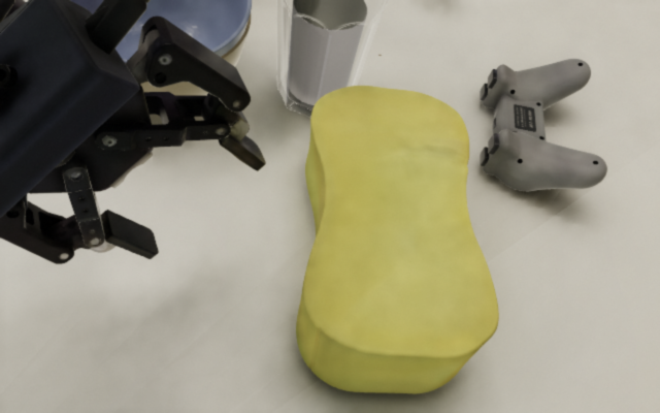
[request] What's the 3D distance the grey game controller located at (524, 140) to the surface at (454, 253)?
(A) 16.8 centimeters (B) 7.9 centimeters
[reply] (A)
[request] Where along the depth axis is the grey game controller located at (524, 140), counting from the camera?
(A) 100.3 centimeters (B) 34.8 centimeters (C) 70.5 centimeters (D) 49.5 centimeters
[reply] (D)
[request] which is deeper the yellow sponge located at (395, 194) or the surface at (557, 68)
(A) the surface at (557, 68) (B) the yellow sponge located at (395, 194)
[reply] (A)
[request] The surface at (201, 332) to the yellow sponge located at (395, 194), how far?
(A) 16.1 centimeters (B) 33.9 centimeters
[reply] (A)
[request] Tell me if the surface at (645, 141) is nearer to the camera than 40 centimeters.
(A) Yes (B) No
[reply] (B)
[request] In the actual world, the surface at (94, 273) is how far from the surface at (229, 136)?
(A) 16.2 centimeters (B) 9.4 centimeters (C) 5.5 centimeters
[reply] (A)
